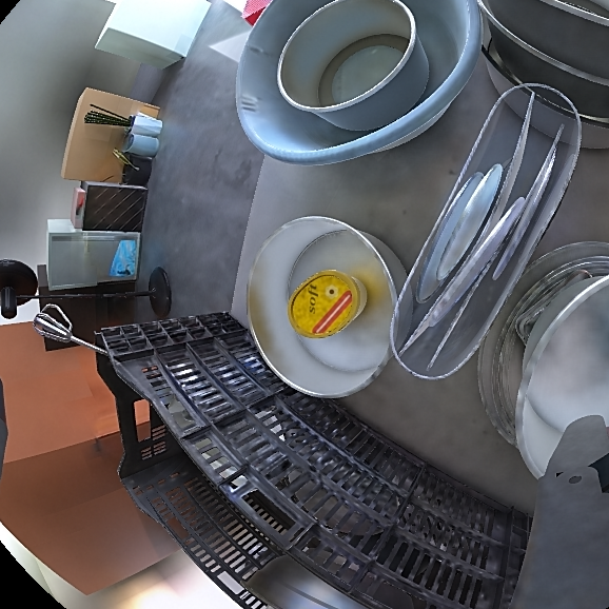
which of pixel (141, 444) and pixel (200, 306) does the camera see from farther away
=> pixel (200, 306)
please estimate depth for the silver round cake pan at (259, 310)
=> around 37.3 centimeters
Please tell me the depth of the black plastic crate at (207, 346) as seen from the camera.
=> around 41.0 centimeters
